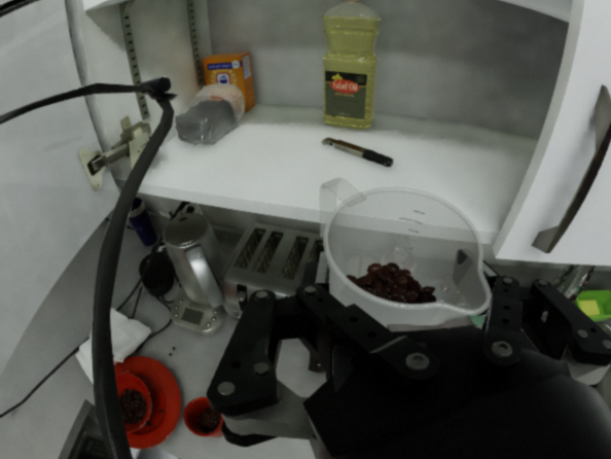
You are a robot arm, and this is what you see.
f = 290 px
For a straight-on approach to the yellow oil bottle at (343, 27), what lateral and vertical repositioning does the gripper need first?
Left: 2.1 cm / up: 22.1 cm
How far forward until the jaws are level with the yellow oil bottle at (343, 27)?
About 27.5 cm
Left or right: which way must the jaws travel to line up with the crumpled bag at (204, 110)?
Left
Teleop check: in the wrist view, should I jog up or down to line up with the crumpled bag at (204, 110), and how far?
Up: 10.3 cm
How much approach distance remains between the fingertips and the crumpled bag at (204, 110)?
About 27.6 cm
